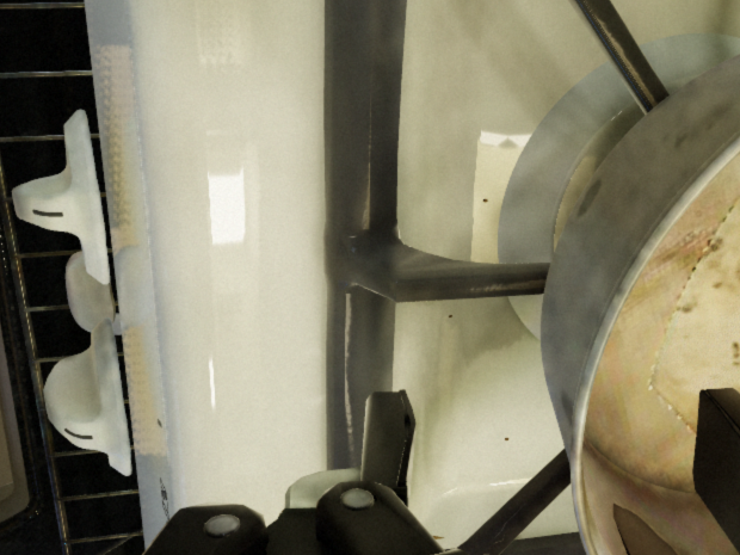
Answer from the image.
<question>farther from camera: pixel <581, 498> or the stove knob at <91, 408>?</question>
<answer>stove knob at <91, 408></answer>
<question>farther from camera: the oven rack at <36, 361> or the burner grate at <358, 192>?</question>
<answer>oven rack</answer>
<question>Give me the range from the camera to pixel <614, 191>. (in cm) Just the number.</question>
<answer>19.2</answer>
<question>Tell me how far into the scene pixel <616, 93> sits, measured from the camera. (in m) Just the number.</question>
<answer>0.252</answer>
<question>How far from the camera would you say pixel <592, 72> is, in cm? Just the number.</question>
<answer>25.3</answer>
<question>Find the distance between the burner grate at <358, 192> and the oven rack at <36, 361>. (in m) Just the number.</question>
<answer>0.429</answer>
